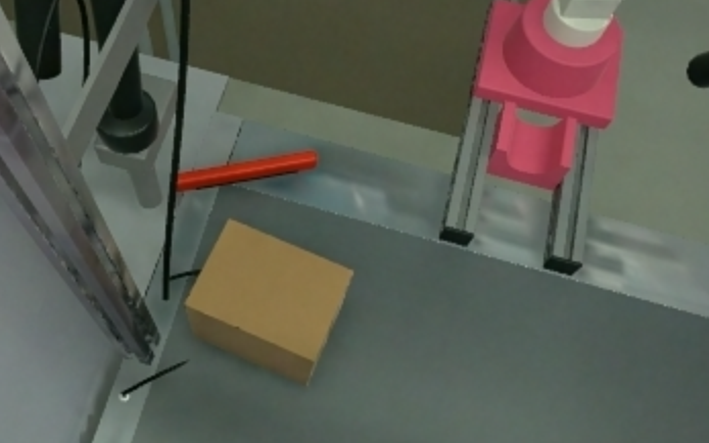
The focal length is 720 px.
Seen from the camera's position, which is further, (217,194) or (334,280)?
(217,194)

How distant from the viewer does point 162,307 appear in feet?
2.220

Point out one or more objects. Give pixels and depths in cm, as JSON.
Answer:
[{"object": "small carton", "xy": [295, 294], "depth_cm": 59.4}, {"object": "red cylinder", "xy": [252, 172], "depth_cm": 72.7}]

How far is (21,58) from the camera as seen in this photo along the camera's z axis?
0.274 metres

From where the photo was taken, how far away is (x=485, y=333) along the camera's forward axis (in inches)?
27.86

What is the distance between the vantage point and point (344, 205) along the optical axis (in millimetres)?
746

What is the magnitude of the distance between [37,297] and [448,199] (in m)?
0.432

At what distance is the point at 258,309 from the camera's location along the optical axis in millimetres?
585

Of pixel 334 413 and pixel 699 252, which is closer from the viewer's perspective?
pixel 334 413

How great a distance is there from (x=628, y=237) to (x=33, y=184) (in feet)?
2.040

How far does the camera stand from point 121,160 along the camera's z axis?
23.98 inches

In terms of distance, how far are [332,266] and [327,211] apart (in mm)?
141

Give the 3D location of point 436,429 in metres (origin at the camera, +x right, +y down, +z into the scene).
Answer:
(0.073, 0.190, 0.664)

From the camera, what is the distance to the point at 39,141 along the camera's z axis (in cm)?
32.5

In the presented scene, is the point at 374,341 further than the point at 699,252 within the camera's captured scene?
No

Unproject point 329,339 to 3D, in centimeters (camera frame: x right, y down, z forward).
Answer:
(-2.4, 11.3, 68.5)

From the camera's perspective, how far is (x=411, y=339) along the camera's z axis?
69.6 centimetres

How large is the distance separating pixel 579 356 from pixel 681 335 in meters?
0.107
